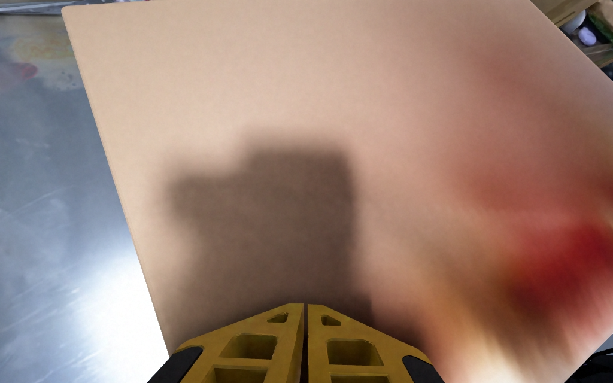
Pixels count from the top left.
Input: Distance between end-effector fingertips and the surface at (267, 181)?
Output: 5.2 cm
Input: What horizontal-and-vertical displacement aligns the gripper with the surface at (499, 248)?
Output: 8.3 cm to the right, 0.1 cm up
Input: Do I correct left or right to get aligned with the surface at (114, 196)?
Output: left
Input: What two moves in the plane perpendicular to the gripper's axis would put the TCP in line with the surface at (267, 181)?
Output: 1.6 cm to the left, 3.1 cm up
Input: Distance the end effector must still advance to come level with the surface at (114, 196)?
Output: 19.7 cm
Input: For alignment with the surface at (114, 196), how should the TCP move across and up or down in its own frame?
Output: 20.5 cm to the left, 5.0 cm down
